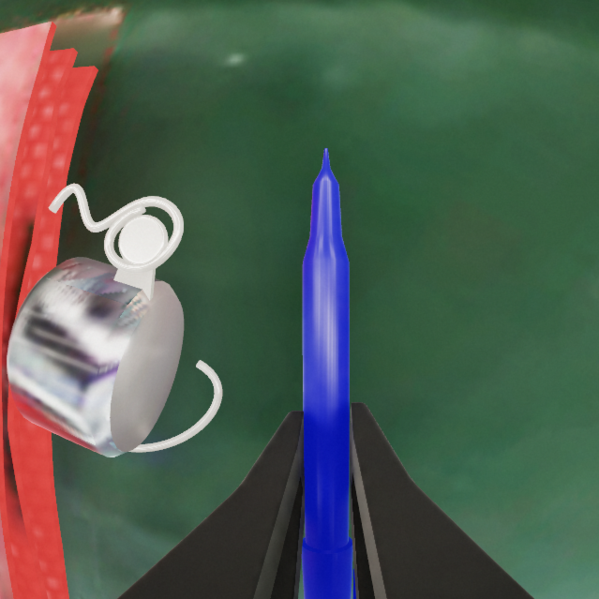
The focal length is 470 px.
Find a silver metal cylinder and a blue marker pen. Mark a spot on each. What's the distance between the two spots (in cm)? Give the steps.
Silver metal cylinder: pixel (73, 366), depth ≈ 8.2 cm
Blue marker pen: pixel (333, 515), depth ≈ 10.0 cm
Gap in the image plane ≈ 6.1 cm
Depth gap = 10.0 - 8.2 = 1.8 cm
Straight-line distance = sqrt(gap in the image plane^2 + depth gap^2) = sqrt(6.1^2 + 1.8^2) = 6.4 cm
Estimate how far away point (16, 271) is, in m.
0.106
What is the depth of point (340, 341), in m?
0.101
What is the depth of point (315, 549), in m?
0.100
